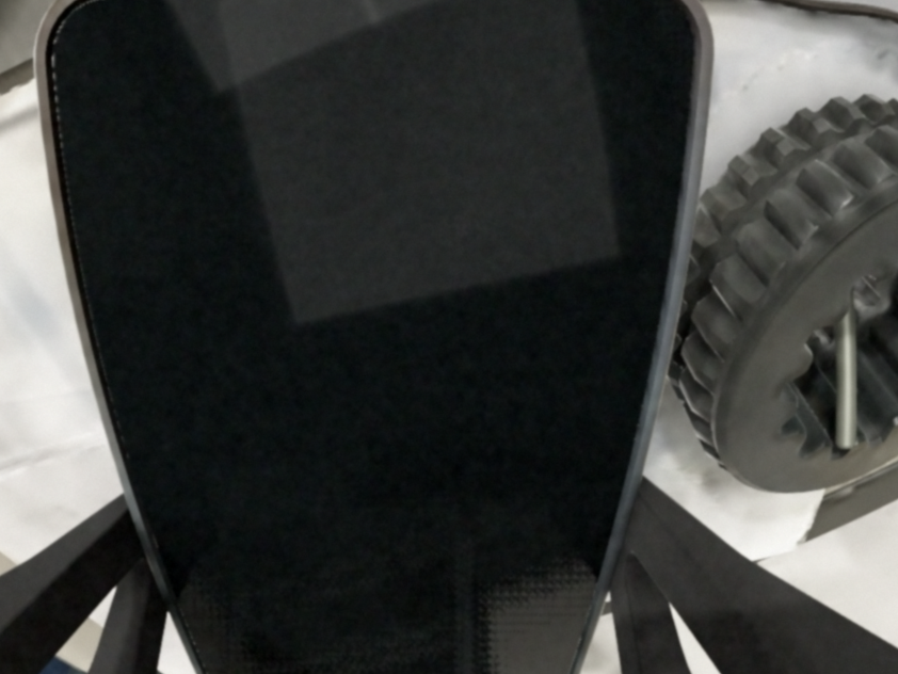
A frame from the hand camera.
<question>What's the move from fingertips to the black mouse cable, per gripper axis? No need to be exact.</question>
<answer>Right by 8 cm, then up by 9 cm, then forward by 4 cm</answer>
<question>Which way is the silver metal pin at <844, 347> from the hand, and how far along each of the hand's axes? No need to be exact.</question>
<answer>Right by 10 cm, then up by 1 cm, then forward by 3 cm</answer>
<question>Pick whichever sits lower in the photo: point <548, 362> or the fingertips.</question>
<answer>The fingertips</answer>
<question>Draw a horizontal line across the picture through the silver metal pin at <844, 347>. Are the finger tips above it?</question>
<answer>No</answer>
